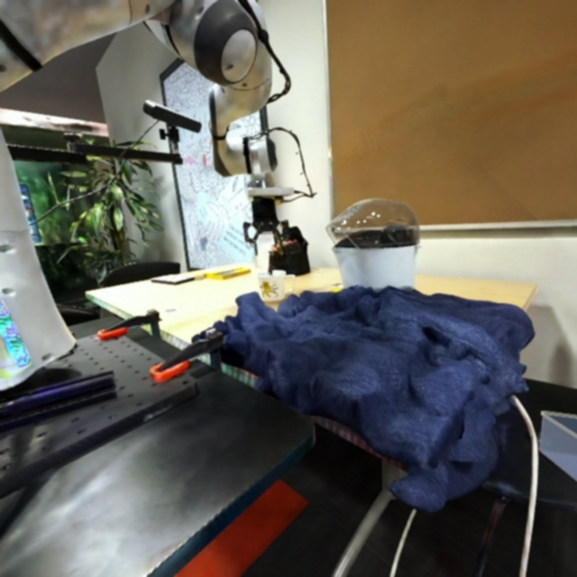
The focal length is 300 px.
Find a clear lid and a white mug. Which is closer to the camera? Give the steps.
Clear lid: pixel (386, 213), depth ~ 54.6 cm
White mug: pixel (273, 285), depth ~ 91.8 cm
Comparison: 54.6 < 91.8
Closer to the camera: clear lid
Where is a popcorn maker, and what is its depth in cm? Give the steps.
Position in the image: (363, 263)
Edge pixels: (336, 262), (416, 259)
Apparent size = sqrt((416 - 336)**2 + (262 - 259)**2) = 80 px
Physical size ~ 15.5 cm
Distance from the camera = focal length * physical size / apparent size = 300 * 15.5 / 80 = 58.1 cm
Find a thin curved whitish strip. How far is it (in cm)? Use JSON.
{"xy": [534, 447], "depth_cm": 45.6}
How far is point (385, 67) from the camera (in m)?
1.135
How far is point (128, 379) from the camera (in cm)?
35.9
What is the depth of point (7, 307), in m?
0.286
